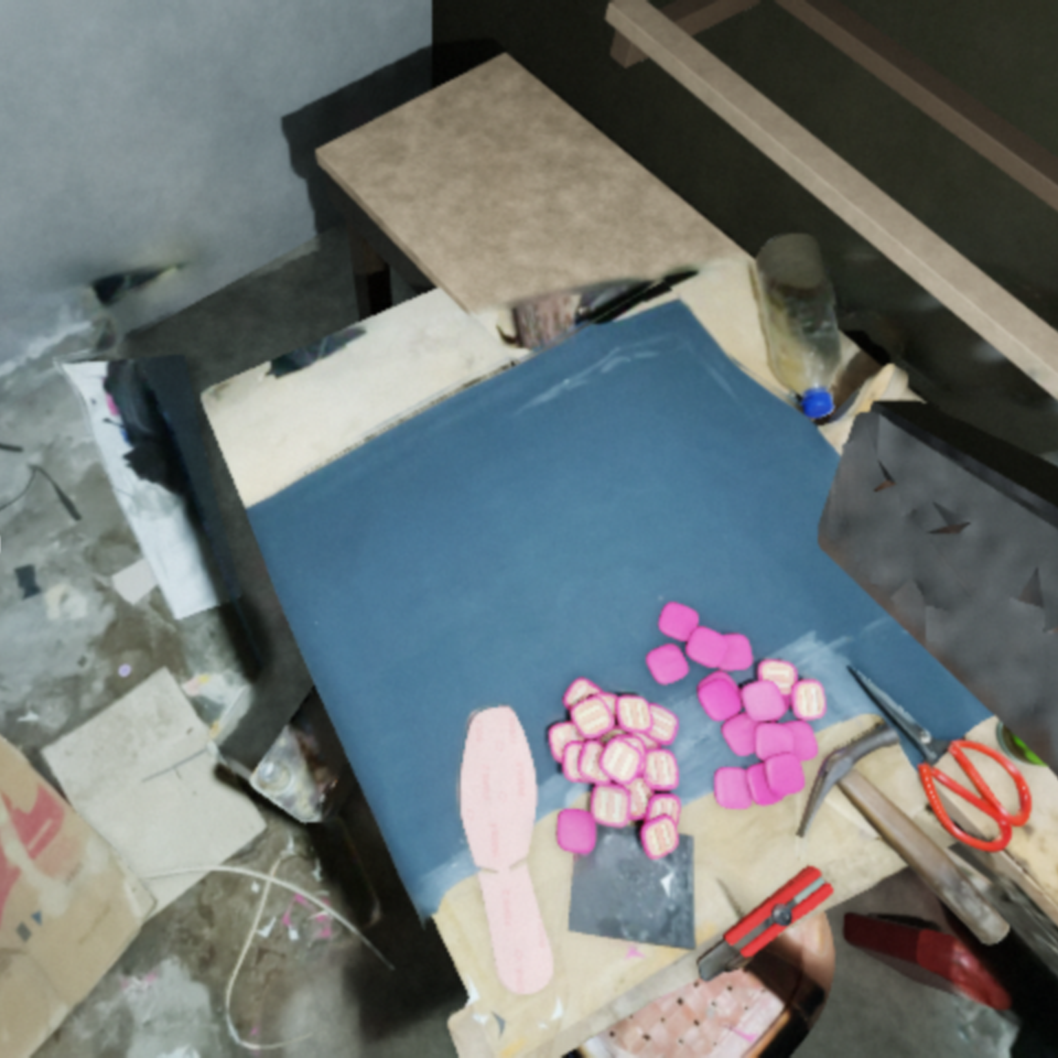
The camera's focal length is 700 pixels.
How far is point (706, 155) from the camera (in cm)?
106.2
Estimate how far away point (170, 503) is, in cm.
138.3
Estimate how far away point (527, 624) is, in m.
0.791
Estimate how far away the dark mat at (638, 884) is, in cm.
68.9
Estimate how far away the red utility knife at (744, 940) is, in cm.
69.1
